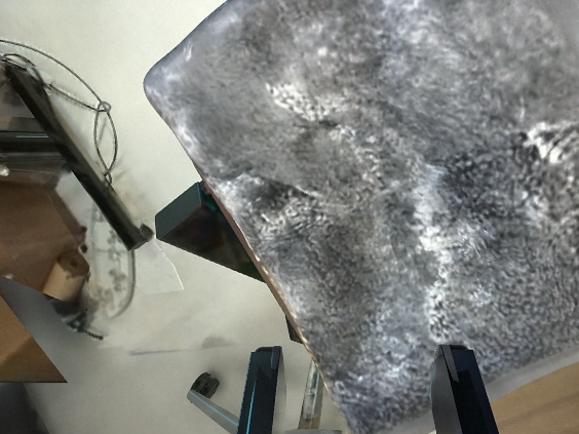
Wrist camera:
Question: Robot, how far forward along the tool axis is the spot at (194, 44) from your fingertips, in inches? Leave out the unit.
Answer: 4.2

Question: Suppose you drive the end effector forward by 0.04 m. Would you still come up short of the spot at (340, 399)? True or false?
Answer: false

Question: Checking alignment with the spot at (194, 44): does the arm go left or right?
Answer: left

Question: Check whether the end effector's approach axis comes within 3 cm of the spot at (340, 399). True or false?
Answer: false

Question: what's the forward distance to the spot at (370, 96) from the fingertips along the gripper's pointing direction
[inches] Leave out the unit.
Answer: 3.4

